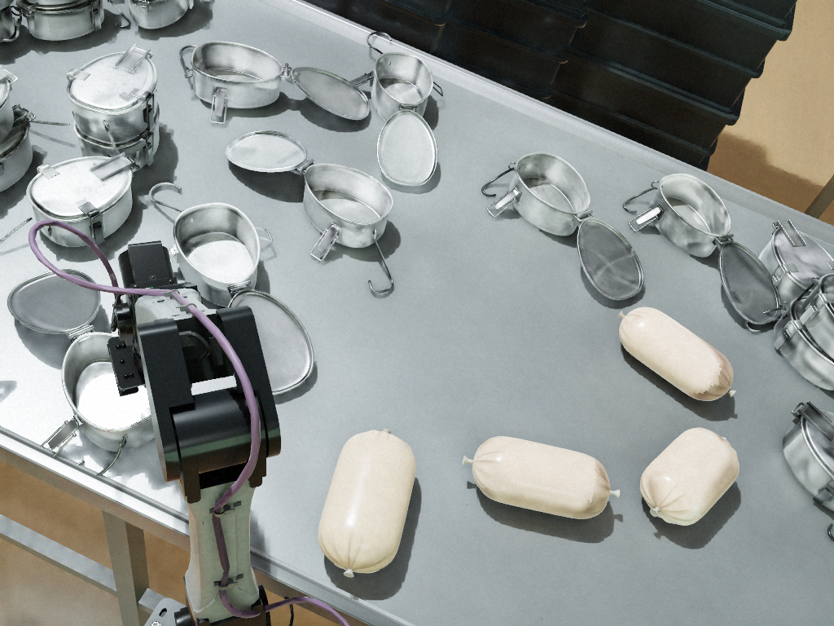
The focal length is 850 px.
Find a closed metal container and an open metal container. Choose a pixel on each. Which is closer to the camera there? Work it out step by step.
Closed metal container: pixel (82, 194), depth ~ 127.5 cm
Open metal container: pixel (223, 65), depth ~ 160.5 cm
Compare the depths: 127.5 < 160.5
Closer to the camera: closed metal container
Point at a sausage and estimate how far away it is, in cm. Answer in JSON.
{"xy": [670, 489], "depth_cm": 115.1}
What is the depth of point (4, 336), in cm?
118.1
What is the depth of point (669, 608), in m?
1.12
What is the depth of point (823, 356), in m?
1.38
